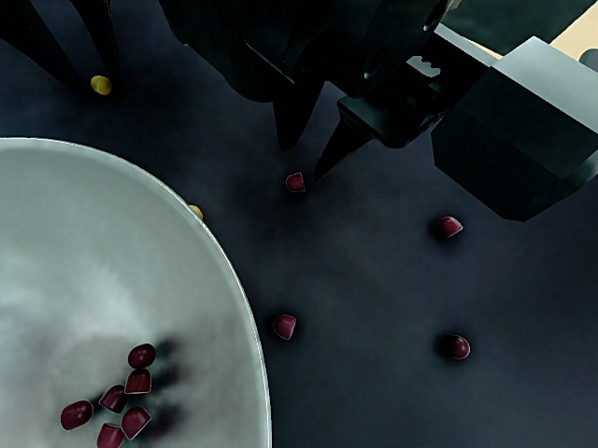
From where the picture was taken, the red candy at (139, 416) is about 146 millimetres away.
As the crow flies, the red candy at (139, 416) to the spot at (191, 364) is 33 millimetres.
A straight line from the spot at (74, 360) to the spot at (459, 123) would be 226 millimetres long.
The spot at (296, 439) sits 162 millimetres from the camera.
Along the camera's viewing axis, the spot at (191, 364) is 159 millimetres out.
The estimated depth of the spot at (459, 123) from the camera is 89 millimetres.
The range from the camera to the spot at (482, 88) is 85 millimetres.
